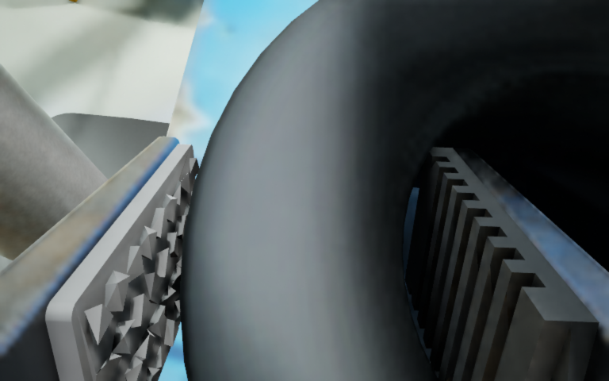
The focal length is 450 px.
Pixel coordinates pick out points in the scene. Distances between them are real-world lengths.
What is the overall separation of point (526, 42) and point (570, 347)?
0.05m

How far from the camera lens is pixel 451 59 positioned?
6.8cm

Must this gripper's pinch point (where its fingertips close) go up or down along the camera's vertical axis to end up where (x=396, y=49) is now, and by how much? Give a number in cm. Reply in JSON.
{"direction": "up", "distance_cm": 2.4}

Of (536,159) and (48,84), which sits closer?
(536,159)

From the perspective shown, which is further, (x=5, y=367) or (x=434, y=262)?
(x=434, y=262)

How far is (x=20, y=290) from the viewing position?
0.03 m

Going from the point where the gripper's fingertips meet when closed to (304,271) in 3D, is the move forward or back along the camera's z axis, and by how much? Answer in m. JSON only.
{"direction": "back", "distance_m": 0.017}

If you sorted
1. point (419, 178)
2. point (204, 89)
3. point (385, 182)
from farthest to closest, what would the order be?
point (204, 89)
point (419, 178)
point (385, 182)

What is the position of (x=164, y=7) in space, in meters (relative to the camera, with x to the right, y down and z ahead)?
(-0.340, -0.444, 1.103)

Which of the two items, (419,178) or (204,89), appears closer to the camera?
(419,178)

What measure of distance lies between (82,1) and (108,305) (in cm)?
128.1

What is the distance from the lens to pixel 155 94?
1.00 meters

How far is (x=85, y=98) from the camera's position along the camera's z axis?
1.00 metres

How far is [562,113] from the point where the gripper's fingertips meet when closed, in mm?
51

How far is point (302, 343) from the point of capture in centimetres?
5.3

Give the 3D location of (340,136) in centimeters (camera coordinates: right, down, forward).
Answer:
(0.5, -0.7, 6.2)

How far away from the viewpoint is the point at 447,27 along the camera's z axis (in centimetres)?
6.9

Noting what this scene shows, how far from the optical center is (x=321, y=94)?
0.206ft

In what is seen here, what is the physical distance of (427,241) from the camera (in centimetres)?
6.5

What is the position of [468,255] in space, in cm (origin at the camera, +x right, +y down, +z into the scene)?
(1.8, 0.7, 4.9)

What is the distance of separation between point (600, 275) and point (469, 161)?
0.088 feet

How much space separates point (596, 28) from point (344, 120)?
1.81 inches

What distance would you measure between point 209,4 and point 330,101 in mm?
160

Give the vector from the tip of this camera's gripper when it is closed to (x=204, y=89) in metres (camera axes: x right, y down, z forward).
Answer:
(-0.041, -0.044, 0.109)

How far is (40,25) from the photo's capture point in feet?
3.54

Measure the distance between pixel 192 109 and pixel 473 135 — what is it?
0.12m

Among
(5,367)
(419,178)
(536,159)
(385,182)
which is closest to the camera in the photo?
(5,367)
